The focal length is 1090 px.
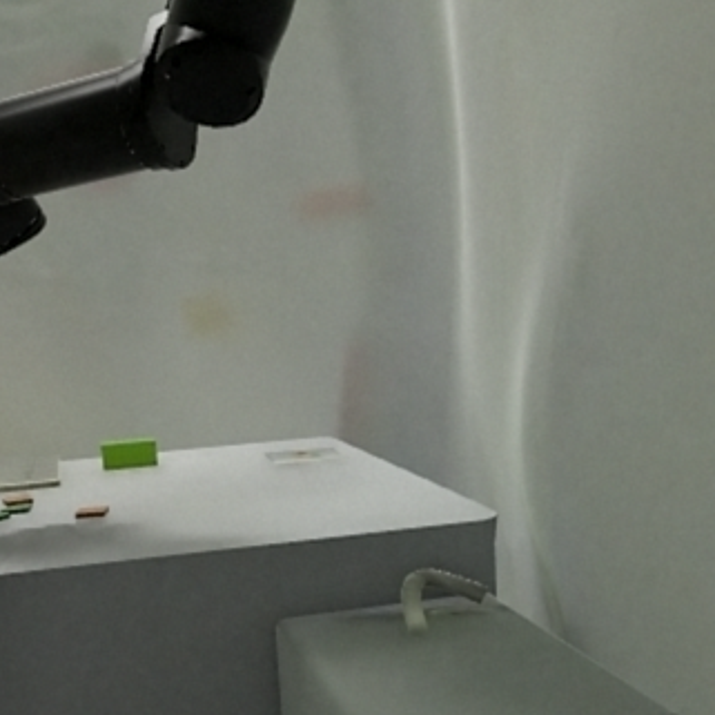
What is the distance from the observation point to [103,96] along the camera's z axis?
31.75 inches

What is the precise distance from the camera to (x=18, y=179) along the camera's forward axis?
2.774 feet

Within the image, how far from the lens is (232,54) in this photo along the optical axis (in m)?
0.730

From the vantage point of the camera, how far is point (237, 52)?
731 millimetres

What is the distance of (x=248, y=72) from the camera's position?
0.739 metres

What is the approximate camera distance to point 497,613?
79.3 centimetres

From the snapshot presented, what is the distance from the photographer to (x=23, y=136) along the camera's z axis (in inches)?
32.57

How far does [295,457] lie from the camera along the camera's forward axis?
1245 mm

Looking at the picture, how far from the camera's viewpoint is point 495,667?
67.6 cm
